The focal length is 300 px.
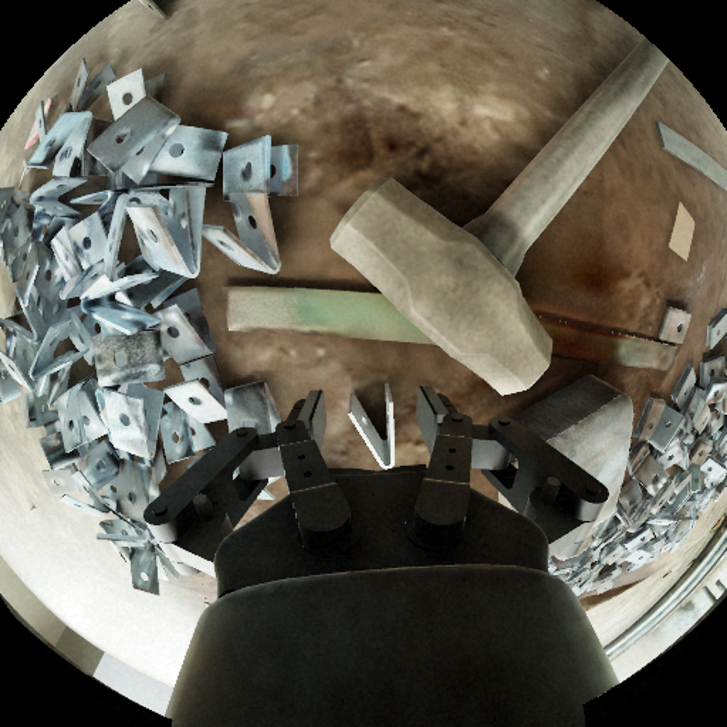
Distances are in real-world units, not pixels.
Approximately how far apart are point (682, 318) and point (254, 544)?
0.32 meters

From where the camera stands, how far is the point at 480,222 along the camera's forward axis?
11.5 centimetres

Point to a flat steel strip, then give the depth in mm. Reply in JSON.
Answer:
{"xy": [331, 305], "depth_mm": 160}

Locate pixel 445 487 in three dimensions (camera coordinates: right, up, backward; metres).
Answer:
(0.020, -0.030, -0.066)

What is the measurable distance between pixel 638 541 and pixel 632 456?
0.19 m

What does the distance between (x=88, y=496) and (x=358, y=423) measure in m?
0.25

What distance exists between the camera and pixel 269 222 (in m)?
0.12

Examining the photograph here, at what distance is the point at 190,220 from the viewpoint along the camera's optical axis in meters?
0.11

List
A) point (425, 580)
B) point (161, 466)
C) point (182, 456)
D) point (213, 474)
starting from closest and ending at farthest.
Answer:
point (425, 580) < point (213, 474) < point (182, 456) < point (161, 466)

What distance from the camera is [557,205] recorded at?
0.10 meters

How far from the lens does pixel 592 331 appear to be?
0.532ft

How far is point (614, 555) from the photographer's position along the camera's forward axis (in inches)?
8.90

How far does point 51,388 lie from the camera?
138mm

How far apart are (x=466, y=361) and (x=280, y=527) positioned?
0.10 meters

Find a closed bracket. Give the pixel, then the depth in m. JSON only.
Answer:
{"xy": [693, 408], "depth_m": 0.169}

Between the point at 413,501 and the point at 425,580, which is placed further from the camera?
the point at 413,501

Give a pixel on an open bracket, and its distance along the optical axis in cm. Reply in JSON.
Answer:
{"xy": [138, 436], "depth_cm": 13.1}

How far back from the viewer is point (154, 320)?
0.436 feet

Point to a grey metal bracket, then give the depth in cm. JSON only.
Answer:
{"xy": [384, 456], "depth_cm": 17.2}

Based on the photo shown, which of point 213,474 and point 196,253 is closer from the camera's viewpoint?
point 213,474

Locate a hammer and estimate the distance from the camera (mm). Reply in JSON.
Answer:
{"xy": [416, 256], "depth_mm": 108}

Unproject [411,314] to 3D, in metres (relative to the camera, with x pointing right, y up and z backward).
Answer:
(0.019, 0.020, -0.117)
